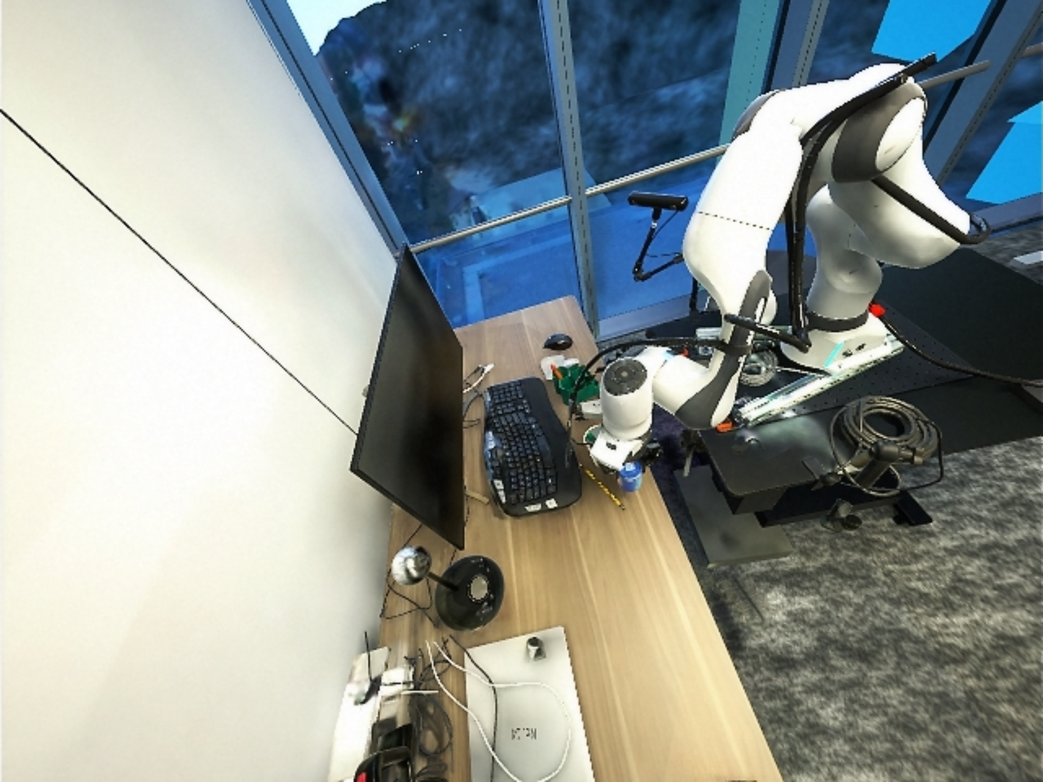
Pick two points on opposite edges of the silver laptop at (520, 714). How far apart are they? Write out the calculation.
Actual size ≈ 21.9 cm
Edges: (468, 725), (578, 703)
Apparent size = √((578 - 468)² + (725 - 703)²) = 112 px
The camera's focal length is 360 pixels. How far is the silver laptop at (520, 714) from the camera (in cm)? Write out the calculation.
Distance from the camera = focal length × actual size / apparent size = 360 × 21.9 / 112 = 70.4 cm
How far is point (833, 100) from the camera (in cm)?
43.6
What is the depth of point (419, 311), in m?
0.95
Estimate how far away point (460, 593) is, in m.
0.76
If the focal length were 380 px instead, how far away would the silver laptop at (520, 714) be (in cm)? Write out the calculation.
Distance from the camera = focal length × actual size / apparent size = 380 × 21.9 / 112 = 74.3 cm
